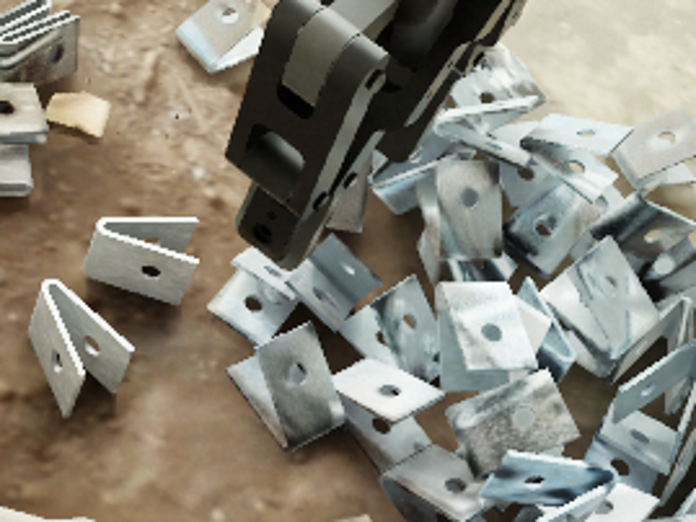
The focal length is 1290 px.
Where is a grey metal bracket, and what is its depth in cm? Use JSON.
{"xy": [50, 337], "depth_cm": 47.8}
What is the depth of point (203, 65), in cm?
62.9
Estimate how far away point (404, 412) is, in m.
0.493
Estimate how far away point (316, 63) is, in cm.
26.8
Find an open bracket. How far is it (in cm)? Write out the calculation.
Location: (301, 401)
Opposite edges: (266, 343), (314, 439)
Apparent span = sqrt((314 - 266)^2 + (439 - 343)^2) = 107 px
Actual span: about 4.1 cm
Depth = focal length * actual span / apparent span = 1290 * 4.1 / 107 = 49.4 cm
